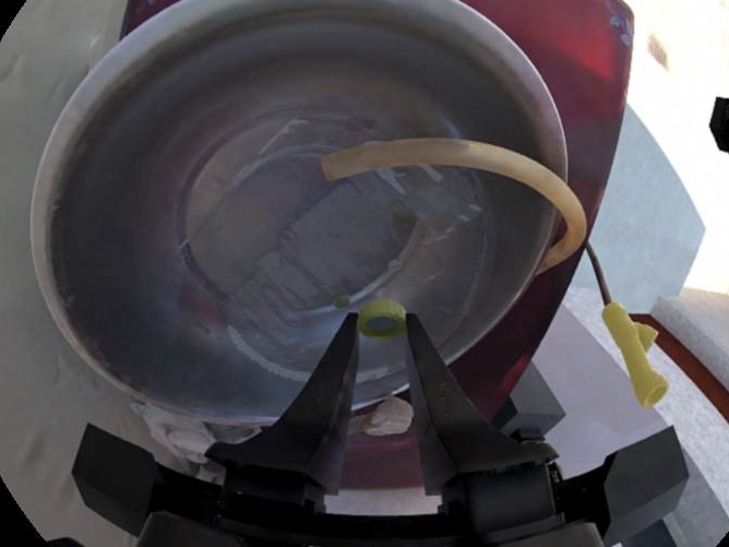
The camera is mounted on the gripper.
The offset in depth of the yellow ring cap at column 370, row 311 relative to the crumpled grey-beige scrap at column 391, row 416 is -19.0 cm.
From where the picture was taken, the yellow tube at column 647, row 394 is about 9.1 cm away.
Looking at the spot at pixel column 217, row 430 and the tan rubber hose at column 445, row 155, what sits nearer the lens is the tan rubber hose at column 445, row 155.
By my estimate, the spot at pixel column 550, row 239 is 21.0 cm from the camera.
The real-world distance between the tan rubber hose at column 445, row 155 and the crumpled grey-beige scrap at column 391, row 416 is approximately 27.3 cm.
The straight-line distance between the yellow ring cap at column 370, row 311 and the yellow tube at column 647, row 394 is 14.1 cm.
